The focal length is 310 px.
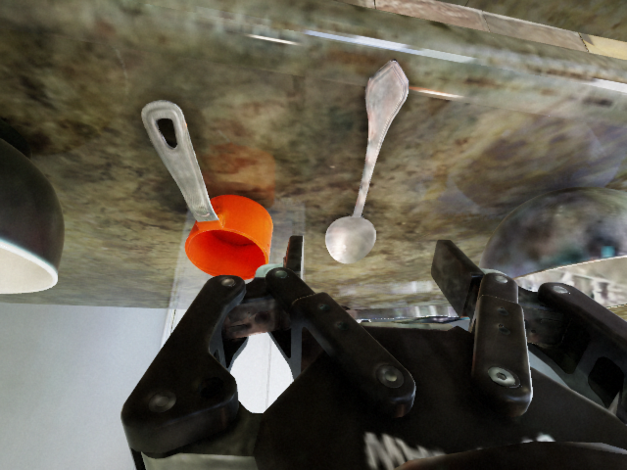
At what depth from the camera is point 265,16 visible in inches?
4.62

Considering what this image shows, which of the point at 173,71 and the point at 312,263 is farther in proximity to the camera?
the point at 312,263

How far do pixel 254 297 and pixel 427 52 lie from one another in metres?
0.119

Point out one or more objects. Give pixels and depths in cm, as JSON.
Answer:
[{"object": "silver spoon", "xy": [348, 239], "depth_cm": 25.6}, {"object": "measuring cup", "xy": [245, 227], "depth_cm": 18.9}]

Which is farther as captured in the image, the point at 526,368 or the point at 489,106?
the point at 489,106

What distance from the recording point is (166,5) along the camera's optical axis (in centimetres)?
11.2

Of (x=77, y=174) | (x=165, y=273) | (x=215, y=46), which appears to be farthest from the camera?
(x=165, y=273)

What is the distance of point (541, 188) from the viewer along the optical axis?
0.664 feet

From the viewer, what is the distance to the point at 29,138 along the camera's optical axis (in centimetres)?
16.1

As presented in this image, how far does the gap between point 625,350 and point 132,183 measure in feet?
0.775

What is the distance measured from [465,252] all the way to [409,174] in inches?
5.73

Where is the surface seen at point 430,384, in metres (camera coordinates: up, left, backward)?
(-0.036, -0.028, -0.076)

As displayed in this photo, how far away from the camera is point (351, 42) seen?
0.405ft

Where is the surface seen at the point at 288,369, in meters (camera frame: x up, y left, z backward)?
(-0.682, 0.126, -1.593)

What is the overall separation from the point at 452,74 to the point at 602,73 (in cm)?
7.3

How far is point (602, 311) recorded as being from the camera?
0.102 metres

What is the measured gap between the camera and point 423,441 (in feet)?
0.208

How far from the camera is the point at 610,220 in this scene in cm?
15.5
